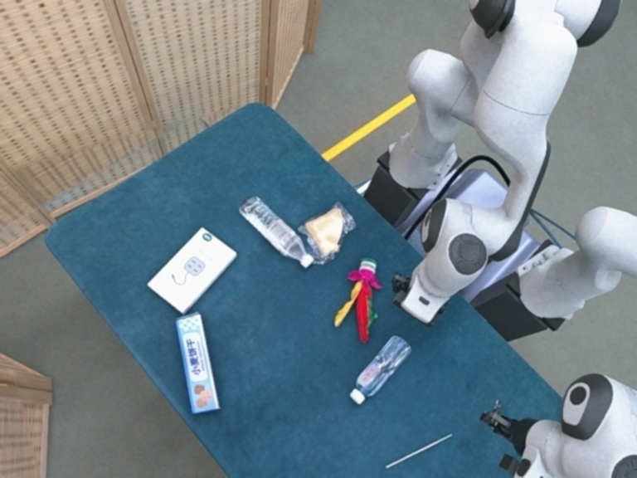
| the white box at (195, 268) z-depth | 43.4 in |
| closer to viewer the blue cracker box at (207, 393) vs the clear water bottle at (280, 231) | The blue cracker box |
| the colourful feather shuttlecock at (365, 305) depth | 44.5 in |
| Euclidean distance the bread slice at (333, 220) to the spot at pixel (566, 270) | 22.7 in |
